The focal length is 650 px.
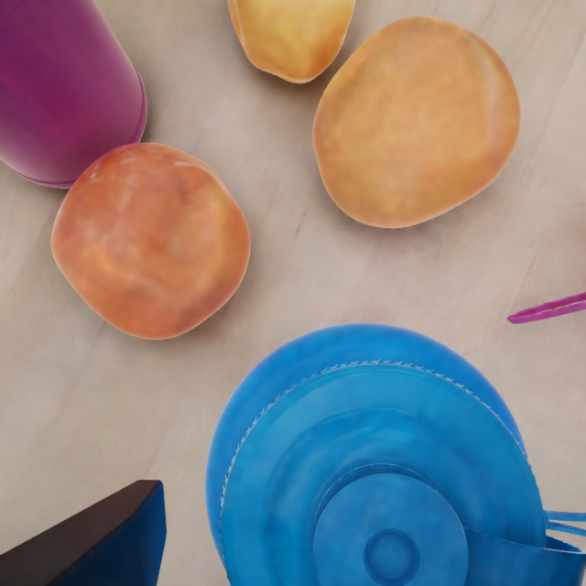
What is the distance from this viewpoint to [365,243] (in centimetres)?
28.2

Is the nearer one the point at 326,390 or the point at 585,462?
the point at 326,390

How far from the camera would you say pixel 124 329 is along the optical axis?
0.799 feet

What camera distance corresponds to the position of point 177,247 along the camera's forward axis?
222mm

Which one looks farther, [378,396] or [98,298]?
[98,298]

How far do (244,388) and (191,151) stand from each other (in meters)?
0.18

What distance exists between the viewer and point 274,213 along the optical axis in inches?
11.31

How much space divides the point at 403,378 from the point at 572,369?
0.20 meters

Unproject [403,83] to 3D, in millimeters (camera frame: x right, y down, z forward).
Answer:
(37, -70, 215)

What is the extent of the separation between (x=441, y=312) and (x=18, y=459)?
0.627 ft

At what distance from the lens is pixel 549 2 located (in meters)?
0.30

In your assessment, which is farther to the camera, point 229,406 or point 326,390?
point 229,406

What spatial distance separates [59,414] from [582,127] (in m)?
0.26

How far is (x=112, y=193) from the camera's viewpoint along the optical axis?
225 millimetres

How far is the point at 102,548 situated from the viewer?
3.16 inches

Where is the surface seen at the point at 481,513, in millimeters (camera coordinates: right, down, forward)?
(25, 29, 86)

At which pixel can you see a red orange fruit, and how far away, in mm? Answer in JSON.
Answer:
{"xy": [153, 230], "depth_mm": 221}

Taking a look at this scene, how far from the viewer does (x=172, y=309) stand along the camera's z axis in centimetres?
22.9
